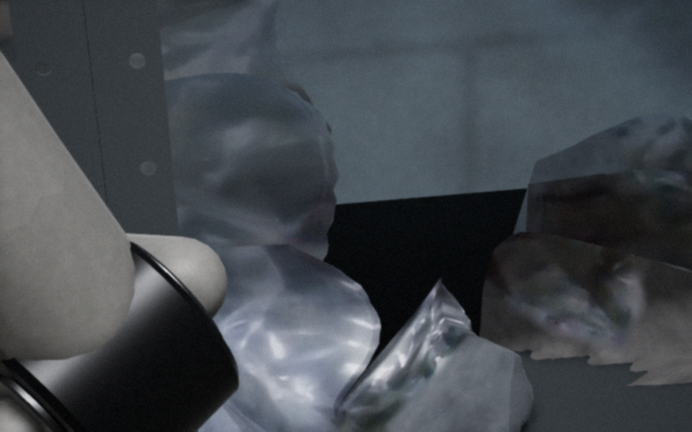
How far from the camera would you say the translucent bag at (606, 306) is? ~1061 millimetres
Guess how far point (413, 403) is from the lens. ~980 millimetres
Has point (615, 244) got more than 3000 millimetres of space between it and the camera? no
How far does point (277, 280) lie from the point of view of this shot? ~992 millimetres
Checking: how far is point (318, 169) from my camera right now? ~1010 millimetres
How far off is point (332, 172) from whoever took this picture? ~1016 millimetres
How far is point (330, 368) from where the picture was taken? ~1002 millimetres
